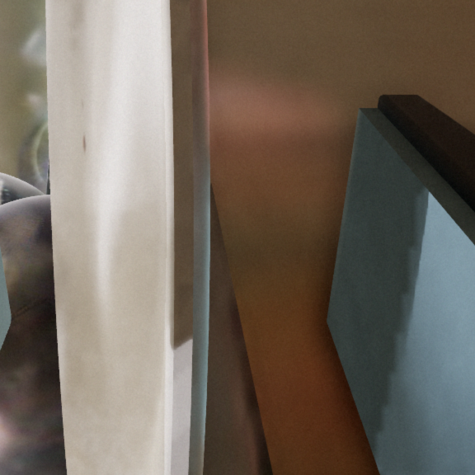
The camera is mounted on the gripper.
Comparing distances from the fingertips to the point at column 431, row 85 and to the point at column 158, row 45, the shorter one belongs to the point at column 158, row 45.
The point at column 141, row 63 lies roughly 5 centimetres from the fingertips.
